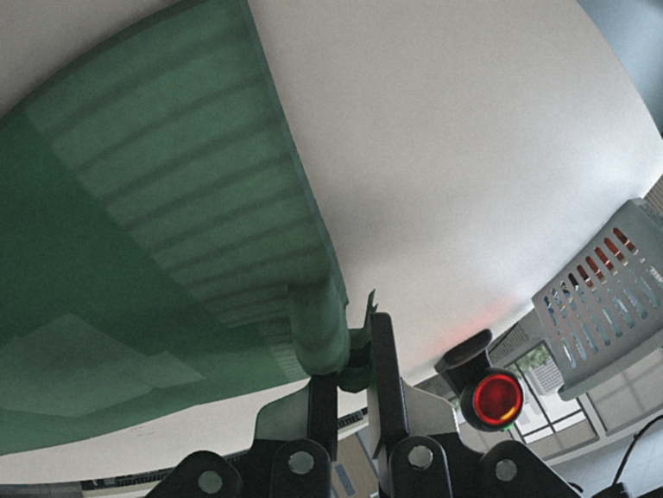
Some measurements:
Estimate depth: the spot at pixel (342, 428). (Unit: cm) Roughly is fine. 105
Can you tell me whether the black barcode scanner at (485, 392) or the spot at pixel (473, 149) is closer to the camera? spot at pixel (473, 149)
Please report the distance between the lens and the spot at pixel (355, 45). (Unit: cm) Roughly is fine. 5
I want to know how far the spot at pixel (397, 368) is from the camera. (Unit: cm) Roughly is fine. 8
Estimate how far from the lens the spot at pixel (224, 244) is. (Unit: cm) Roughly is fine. 6
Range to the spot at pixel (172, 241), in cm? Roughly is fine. 6
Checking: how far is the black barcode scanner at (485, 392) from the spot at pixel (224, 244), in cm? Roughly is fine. 45
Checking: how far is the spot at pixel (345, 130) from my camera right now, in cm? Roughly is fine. 7
